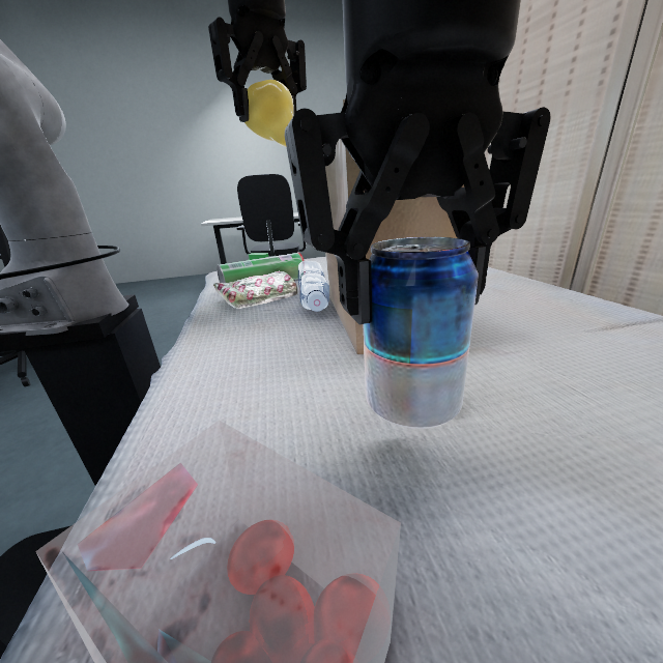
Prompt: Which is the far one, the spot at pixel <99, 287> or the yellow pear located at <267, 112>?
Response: The spot at pixel <99, 287>.

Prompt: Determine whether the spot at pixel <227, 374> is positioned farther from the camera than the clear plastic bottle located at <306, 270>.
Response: No.

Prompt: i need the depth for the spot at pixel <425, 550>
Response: Roughly 178 mm.

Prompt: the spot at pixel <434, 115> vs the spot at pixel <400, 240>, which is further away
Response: The spot at pixel <400, 240>.

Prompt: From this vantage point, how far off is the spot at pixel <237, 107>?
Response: Roughly 437 mm.

